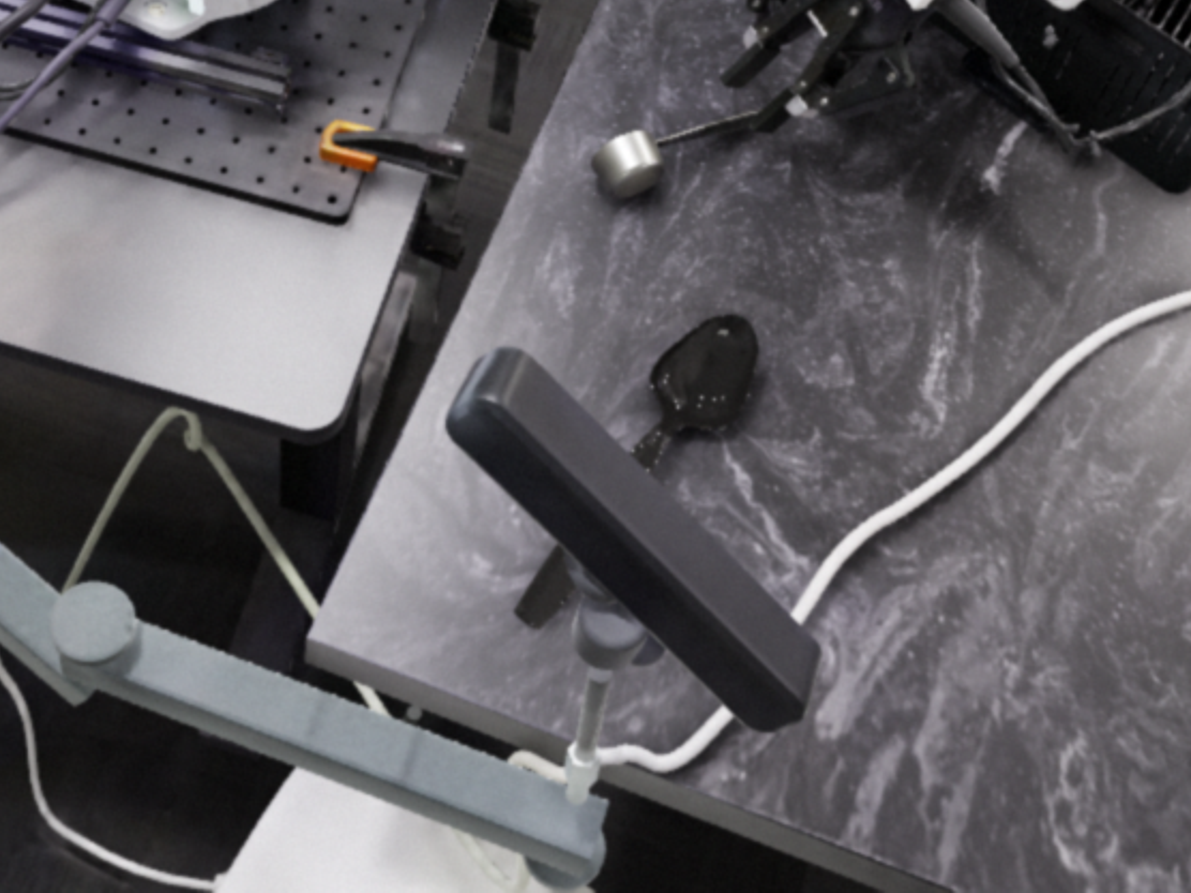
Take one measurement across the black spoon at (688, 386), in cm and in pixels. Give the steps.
Real span: about 5.7 cm
Edge pixels: (659, 357), (728, 426)
Span in pixels = sqrt((728 - 659)^2 + (426 - 357)^2) = 98 px
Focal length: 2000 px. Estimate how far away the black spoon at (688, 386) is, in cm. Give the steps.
Depth = focal length * real span / span in pixels = 2000 * 5.7 / 98 = 116.3 cm
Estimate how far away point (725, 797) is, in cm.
106.1
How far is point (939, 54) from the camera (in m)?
1.342
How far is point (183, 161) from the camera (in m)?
1.338
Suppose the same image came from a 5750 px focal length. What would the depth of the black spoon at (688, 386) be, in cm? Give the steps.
Depth = focal length * real span / span in pixels = 5750 * 5.7 / 98 = 334.4 cm
